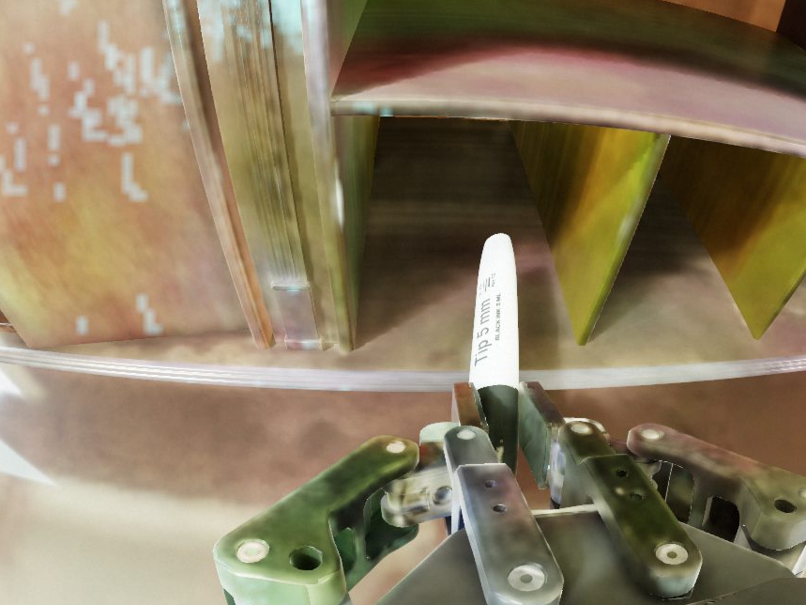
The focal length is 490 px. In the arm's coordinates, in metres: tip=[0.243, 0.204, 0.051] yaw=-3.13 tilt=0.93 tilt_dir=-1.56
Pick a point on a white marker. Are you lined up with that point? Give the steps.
White marker: at (496, 276)
Where the gripper would land if it went straight down: (487, 428)
Offset right in the image ≈ 0.008 m
Offset up in the image ≈ 0.063 m
Image right, in the arm's axes = (cos(yaw), sin(yaw)) = (cos(-3.13), sin(-3.13)) = (-1.000, -0.012)
Image up, in the arm's axes = (-sin(yaw), cos(yaw)) = (0.012, -1.000)
Move = offset right * image right + offset up * image up = 0.008 * (-1.000, -0.012) + 0.063 * (0.012, -1.000) = (-0.007, -0.063) m
New position = tip + move = (0.243, 0.204) + (-0.007, -0.063) = (0.236, 0.141) m
Distance to move = sqrt((-0.007)^2 + (-0.063)^2) = 0.063 m
Lined up (within 0.02 m)? 0.063 >= 0.02, so no
